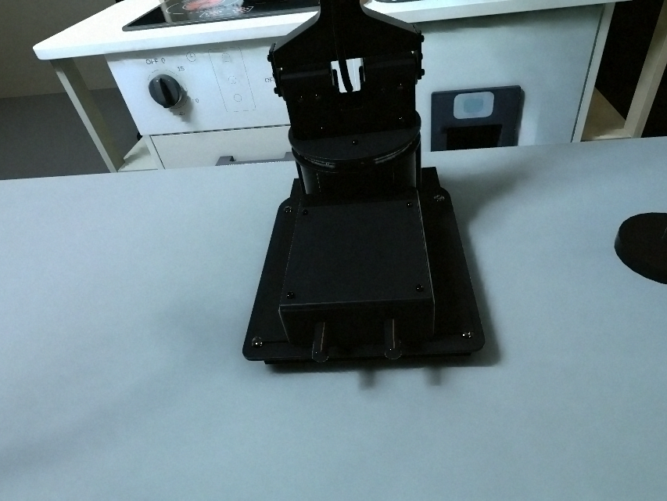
hey which is further back, the surface at 188,172 or the surface at 292,74
1) the surface at 188,172 2) the surface at 292,74
1
If you stretched a string from the surface at 480,38 straight to the surface at 292,74, how long would it be?
1) 6.1 inches 2) 4.3 inches 3) 12.4 inches 4) 8.7 inches
3
Looking at this photo, what's the depth of the surface at 74,312?
1) 14.1 inches 2) 3.2 inches 3) 5.3 inches 4) 8.6 inches
1
